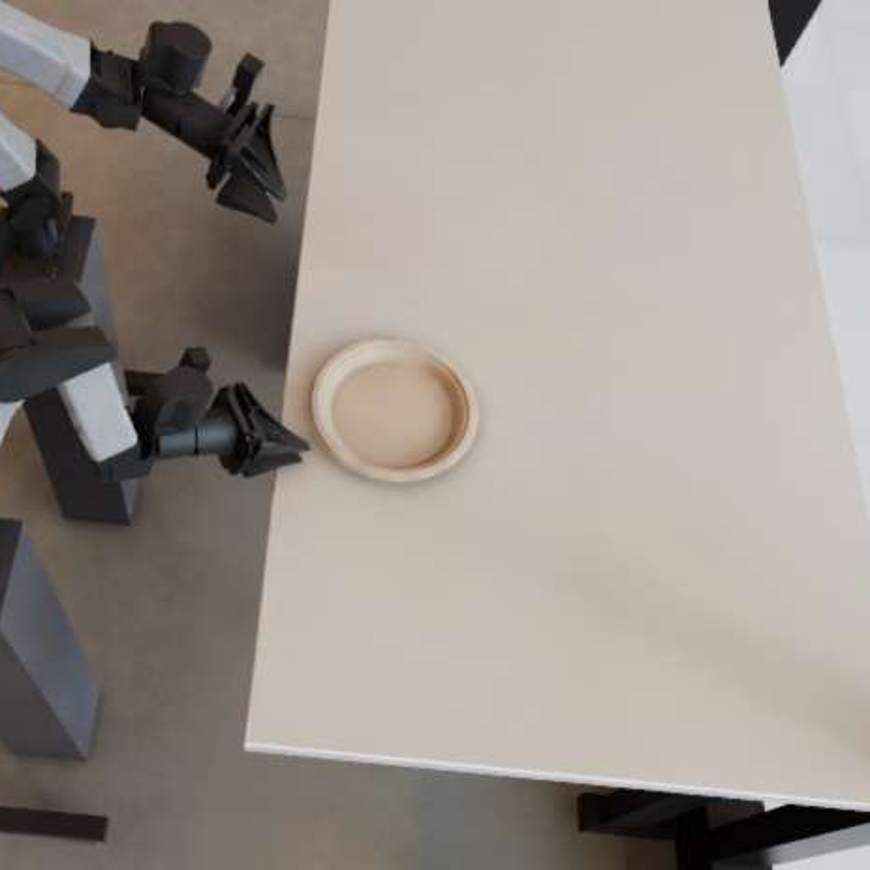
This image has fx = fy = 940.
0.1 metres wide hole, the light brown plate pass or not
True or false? False.
